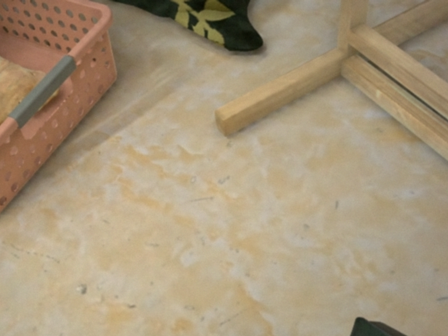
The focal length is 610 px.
Estimate the left/right move needed to align the gripper with the wooden drying rack stand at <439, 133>. Report lengths in m.
right by 0.209 m
Approach-axis distance from fingertips to the wooden drying rack stand, please. Report lengths in m.
0.292 m
What lateral offset separates the point at <435, 188> from the gripper's fingertips? Report lengths in m.
right by 0.204 m
how far is the point at <390, 80> off the gripper centerline, left or right? Report lengths in m.
right by 0.186 m
